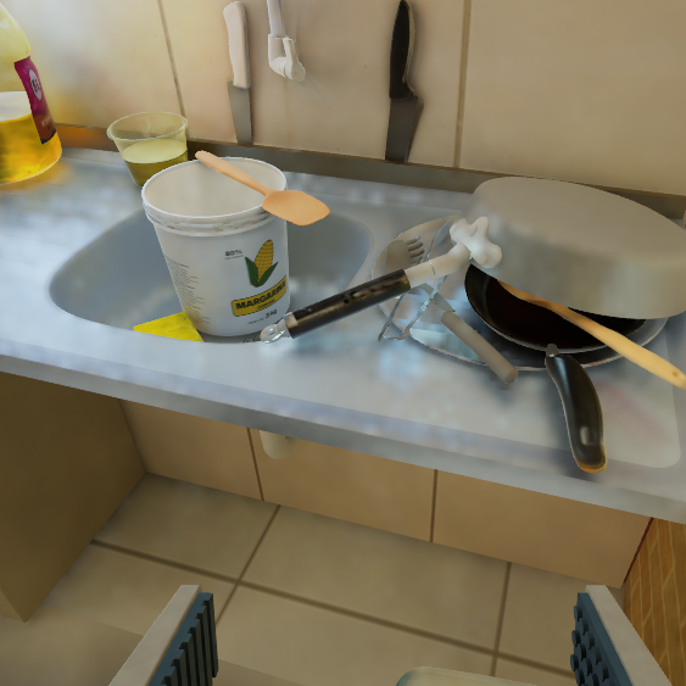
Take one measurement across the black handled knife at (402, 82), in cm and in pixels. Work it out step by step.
Actual size ≈ 21.9 cm
Endpoints: (399, 160), (407, 1)
Size in pixels = √((407 - 399)² + (160 - 1)²) = 159 px
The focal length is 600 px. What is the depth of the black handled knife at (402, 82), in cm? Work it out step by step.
Depth = focal length × actual size / size in pixels = 600 × 21.9 / 159 = 82.6 cm
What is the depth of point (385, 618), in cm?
136.3
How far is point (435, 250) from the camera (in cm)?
81.0
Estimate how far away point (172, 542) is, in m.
1.511
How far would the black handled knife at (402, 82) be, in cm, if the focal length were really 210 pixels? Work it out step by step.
Depth = focal length × actual size / size in pixels = 210 × 21.9 / 159 = 28.9 cm
